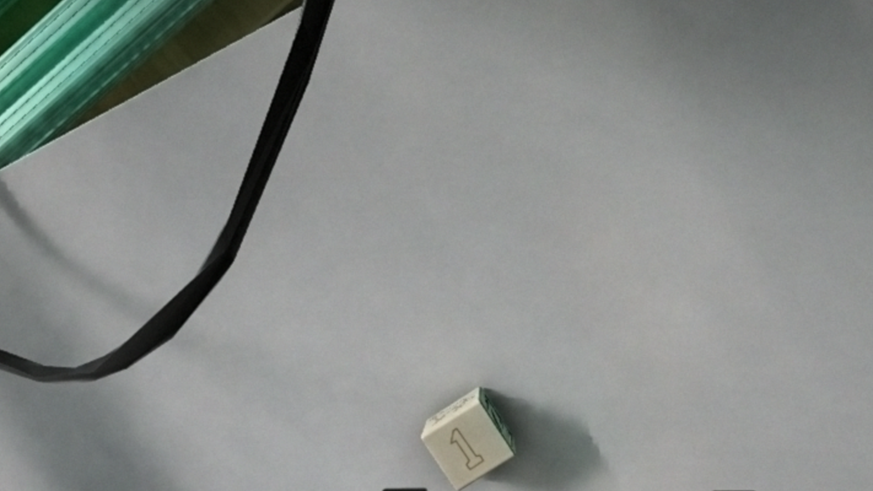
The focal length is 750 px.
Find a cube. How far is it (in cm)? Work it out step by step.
Pixel: (462, 433)
Edge pixels: (448, 407), (489, 472)
Apparent span = sqrt((489 - 448)^2 + (472 - 407)^2) = 77 px
Physical span: about 3.6 cm
Distance = focal length * physical span / apparent span = 750 * 3.6 / 77 = 35.1 cm
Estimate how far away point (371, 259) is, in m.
0.344
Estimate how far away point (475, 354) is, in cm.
35.0
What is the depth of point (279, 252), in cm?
34.3
